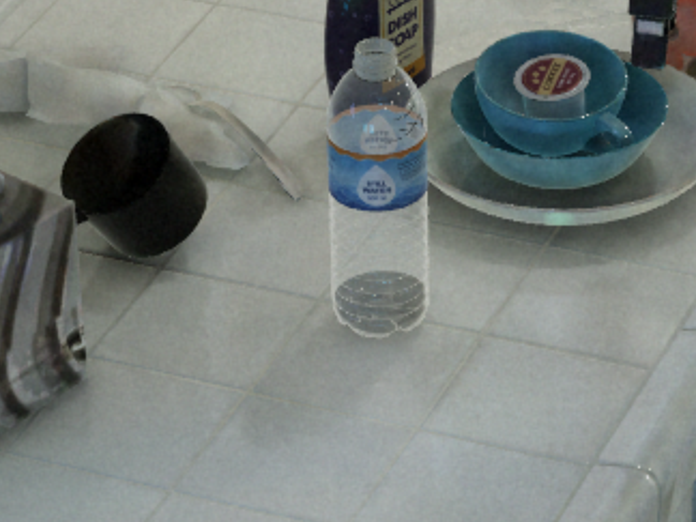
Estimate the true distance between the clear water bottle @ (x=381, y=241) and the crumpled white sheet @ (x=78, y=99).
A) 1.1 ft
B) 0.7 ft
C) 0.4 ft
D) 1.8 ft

A

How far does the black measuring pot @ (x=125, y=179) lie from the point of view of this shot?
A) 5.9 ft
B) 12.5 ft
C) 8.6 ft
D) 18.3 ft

C

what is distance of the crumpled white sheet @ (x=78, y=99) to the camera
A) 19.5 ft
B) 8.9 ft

B

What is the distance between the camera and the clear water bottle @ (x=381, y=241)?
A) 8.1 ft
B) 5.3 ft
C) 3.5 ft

A

